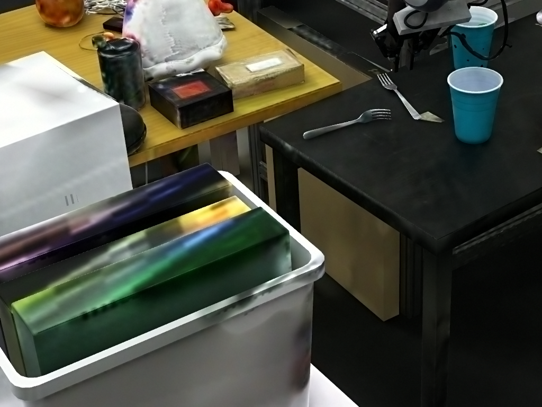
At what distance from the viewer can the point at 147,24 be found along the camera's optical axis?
86.62 inches

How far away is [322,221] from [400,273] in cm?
26.0

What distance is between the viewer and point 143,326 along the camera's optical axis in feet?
4.586

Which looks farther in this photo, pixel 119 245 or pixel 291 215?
pixel 291 215

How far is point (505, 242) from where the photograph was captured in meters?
2.894

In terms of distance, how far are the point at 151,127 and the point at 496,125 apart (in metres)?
0.639

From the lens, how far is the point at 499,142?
2067 millimetres

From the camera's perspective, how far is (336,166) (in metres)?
2.032

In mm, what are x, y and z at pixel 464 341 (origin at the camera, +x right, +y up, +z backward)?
(460, -327, -2731)

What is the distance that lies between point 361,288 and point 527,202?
0.960 metres

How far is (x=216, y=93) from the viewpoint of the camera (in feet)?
7.043

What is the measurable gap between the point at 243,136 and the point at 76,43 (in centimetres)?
117.9

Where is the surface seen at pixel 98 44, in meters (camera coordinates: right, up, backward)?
(-0.323, 0.298, -2.153)

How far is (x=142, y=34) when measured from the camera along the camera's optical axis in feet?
7.242

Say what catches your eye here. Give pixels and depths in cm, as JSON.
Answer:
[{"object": "black box", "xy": [191, 116], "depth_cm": 213.1}, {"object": "empty blue cup", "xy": [468, 93], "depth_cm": 199.6}, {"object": "small box", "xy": [276, 72], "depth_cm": 222.5}, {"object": "dark cylinder", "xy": [124, 57], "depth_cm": 213.5}, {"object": "fork", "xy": [408, 107], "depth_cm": 218.3}]

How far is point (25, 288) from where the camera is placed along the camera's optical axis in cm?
142.1

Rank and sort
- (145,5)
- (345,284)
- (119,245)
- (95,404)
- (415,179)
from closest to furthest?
(95,404)
(119,245)
(415,179)
(145,5)
(345,284)

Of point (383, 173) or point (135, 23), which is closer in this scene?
point (383, 173)
